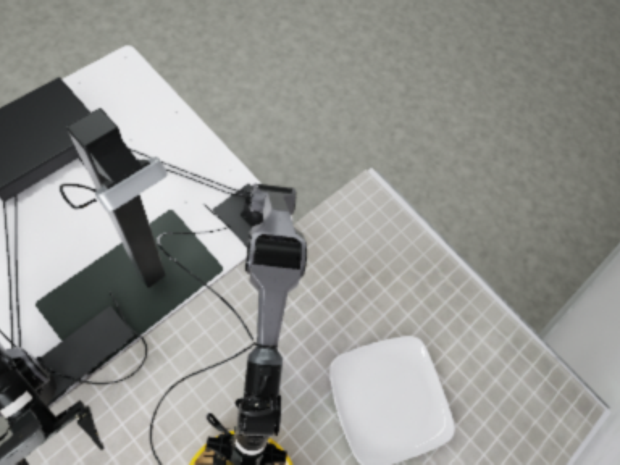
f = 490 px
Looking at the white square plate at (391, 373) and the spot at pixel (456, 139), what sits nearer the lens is the white square plate at (391, 373).
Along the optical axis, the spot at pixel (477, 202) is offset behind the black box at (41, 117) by 1081 millimetres.
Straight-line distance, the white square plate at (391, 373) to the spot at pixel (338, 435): 175 millimetres.
